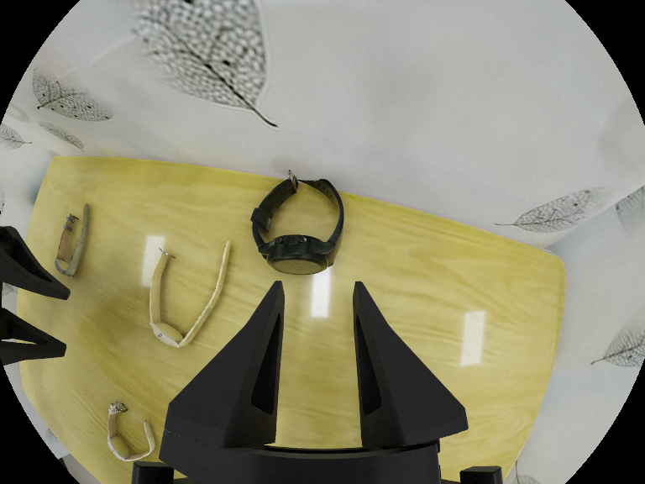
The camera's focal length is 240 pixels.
Which is closer to where the photo was taken from, the white watch at pixel [114, 410] or the grey watch at pixel [65, 268]?
A) the grey watch B) the white watch
B)
I want to know how far the beige watch at pixel [162, 329] is from the camera.
A) 29.2 centimeters B) 16.9 centimeters
B)
Between the black watch at pixel [292, 255] and the spot at [327, 181], which is further from where the shot was taken?
A) the spot at [327, 181] B) the black watch at pixel [292, 255]
A)
Quick one: depth of the spot at [497, 290]?
A) 10.4 centimeters B) 20.1 centimeters
B)
Estimate the true distance between the beige watch at pixel [162, 329] and the grey watch at pixel [65, 268].
A) 14.2 centimeters B) 21.8 centimeters
B)
Need depth of the spot at [158, 319] from the camera.
A) 38.2 centimeters B) 80.0 centimeters C) 18.2 centimeters
C)
In this photo, does the spot at [217, 340] lie less than 9.5 centimeters from the point the shot was taken from?
A) Yes B) No
B)
